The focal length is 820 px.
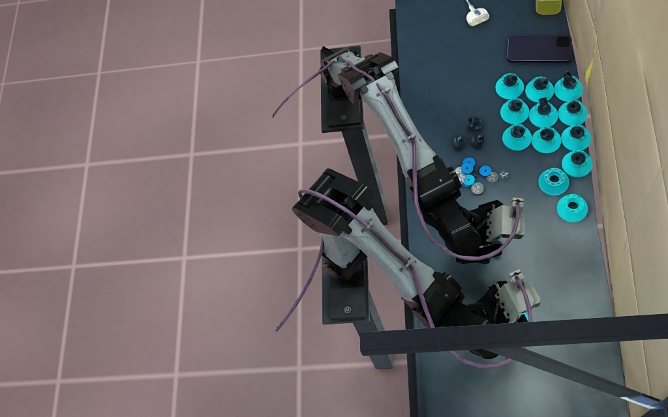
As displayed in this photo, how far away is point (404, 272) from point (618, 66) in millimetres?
567

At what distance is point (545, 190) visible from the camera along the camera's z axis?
5.689ft

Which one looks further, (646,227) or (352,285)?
(352,285)

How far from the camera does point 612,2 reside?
1504 mm

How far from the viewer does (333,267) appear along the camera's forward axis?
62.44 inches

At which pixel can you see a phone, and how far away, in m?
[521,46], 1.889 m

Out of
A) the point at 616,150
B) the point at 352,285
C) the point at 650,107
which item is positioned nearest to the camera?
the point at 650,107

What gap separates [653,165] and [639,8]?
0.842 feet

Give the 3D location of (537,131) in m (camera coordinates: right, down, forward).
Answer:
(0.442, -0.166, 1.770)

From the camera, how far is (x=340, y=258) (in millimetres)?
1530

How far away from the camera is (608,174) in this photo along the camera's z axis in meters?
1.62

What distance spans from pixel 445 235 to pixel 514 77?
533 millimetres

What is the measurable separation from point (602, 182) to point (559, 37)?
0.39 m

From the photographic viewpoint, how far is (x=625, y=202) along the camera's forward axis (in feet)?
4.87

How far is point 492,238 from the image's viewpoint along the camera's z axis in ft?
4.95

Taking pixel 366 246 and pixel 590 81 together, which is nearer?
pixel 366 246

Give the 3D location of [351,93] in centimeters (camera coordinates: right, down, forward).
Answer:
(3.2, -21.3, 151.0)

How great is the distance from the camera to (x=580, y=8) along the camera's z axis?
5.861 ft
